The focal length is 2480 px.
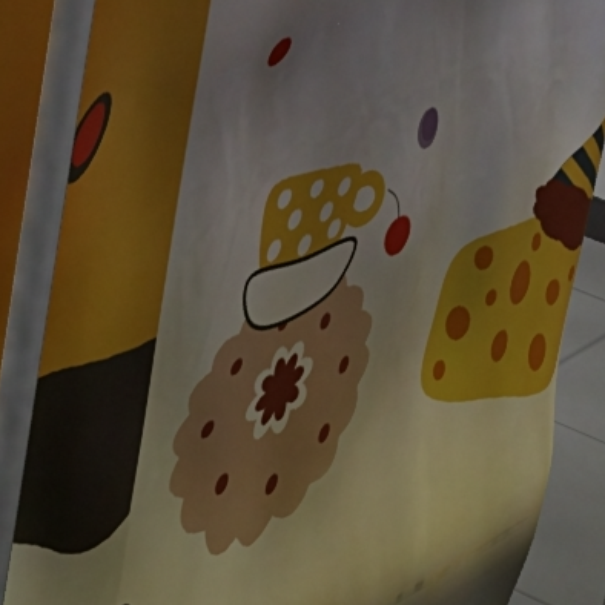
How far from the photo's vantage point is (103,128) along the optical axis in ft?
5.510

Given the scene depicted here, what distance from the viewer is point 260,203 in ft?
6.174

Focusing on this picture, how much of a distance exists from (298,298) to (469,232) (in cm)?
27.9

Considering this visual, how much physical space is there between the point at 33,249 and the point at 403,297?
0.771m

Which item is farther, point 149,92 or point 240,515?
point 240,515

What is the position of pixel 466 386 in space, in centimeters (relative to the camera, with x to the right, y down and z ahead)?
(14.9, 7.7, 227.6)

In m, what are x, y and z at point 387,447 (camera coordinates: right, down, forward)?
(0.075, 0.128, 2.195)

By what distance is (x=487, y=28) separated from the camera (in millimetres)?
2107

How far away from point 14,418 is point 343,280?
0.627 meters

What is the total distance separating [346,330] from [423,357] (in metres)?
0.174

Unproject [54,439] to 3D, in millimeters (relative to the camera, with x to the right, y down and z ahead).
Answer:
(-176, 97, 1754)

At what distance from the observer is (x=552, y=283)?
7.734ft

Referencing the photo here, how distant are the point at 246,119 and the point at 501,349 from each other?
1.839ft

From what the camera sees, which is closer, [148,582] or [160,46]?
[160,46]

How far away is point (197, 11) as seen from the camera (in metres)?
1.718

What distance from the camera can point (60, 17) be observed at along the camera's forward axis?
133.8cm

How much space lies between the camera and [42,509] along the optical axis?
5.814 ft

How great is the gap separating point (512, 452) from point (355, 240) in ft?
1.474

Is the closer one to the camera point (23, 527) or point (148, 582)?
point (23, 527)

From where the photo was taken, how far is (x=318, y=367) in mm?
2028

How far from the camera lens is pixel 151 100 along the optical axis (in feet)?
5.674
